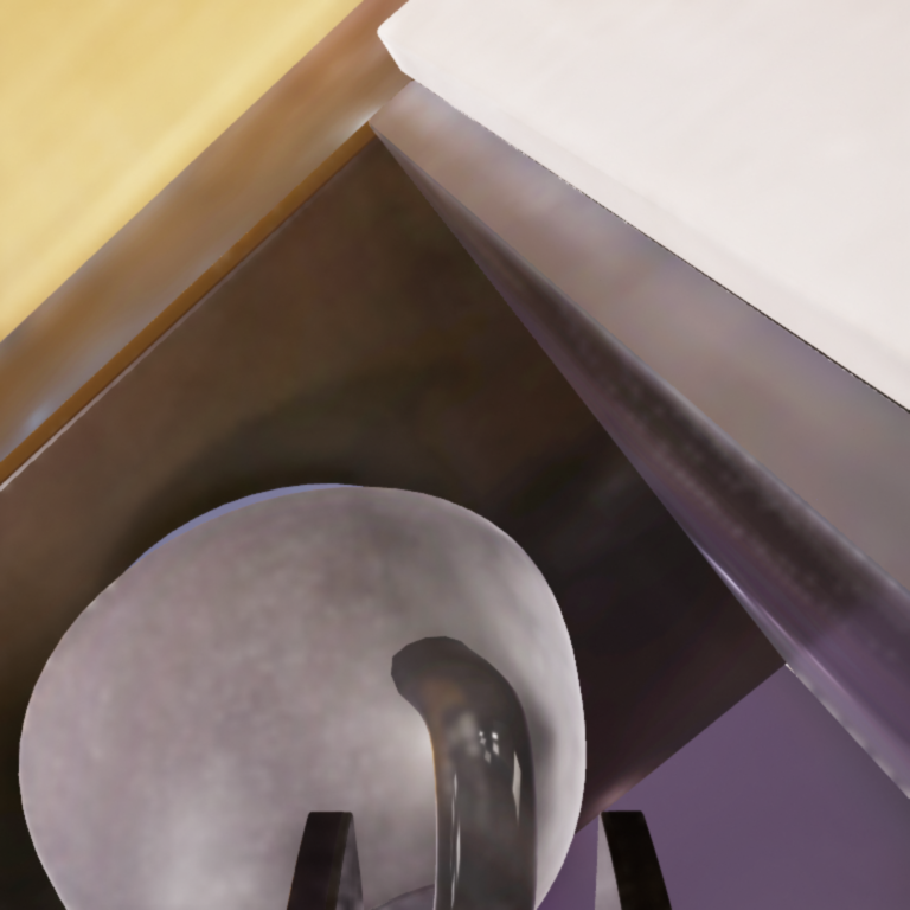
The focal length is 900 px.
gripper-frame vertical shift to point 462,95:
12 cm up
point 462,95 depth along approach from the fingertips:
3 cm
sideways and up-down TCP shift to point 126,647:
6 cm to the left / 2 cm up
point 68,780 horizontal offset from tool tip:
7 cm to the left
